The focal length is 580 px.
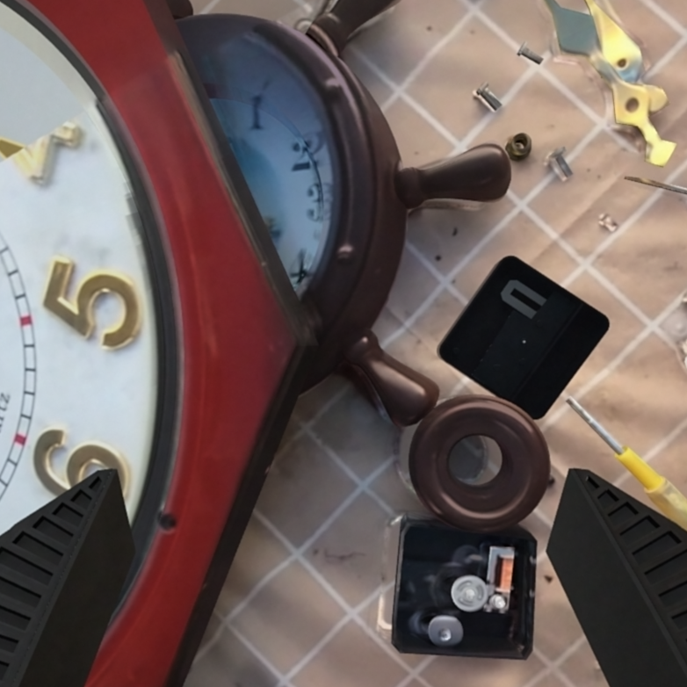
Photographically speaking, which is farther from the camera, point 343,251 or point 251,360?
point 343,251

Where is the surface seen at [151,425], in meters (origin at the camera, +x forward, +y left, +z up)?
(0.230, 0.078, -0.033)

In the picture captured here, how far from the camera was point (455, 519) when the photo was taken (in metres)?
0.24

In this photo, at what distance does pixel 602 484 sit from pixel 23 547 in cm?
12.2

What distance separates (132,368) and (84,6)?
0.14 m

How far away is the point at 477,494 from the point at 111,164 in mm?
203

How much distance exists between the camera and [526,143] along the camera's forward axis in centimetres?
27.4

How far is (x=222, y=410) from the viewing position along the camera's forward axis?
21.3 cm

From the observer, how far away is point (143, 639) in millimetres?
220

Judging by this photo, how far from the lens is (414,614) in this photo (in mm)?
274

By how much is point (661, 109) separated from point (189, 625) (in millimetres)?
298

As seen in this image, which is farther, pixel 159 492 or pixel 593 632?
pixel 159 492

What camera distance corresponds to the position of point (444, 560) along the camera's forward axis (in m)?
0.27

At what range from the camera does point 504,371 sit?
0.884 feet

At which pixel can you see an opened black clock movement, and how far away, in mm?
[484,574], 272 mm

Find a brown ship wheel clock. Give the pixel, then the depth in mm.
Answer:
(331,137), 260 mm

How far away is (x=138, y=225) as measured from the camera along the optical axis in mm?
231

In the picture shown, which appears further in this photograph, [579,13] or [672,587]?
[579,13]

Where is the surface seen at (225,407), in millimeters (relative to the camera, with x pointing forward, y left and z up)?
(213, 44, -24)
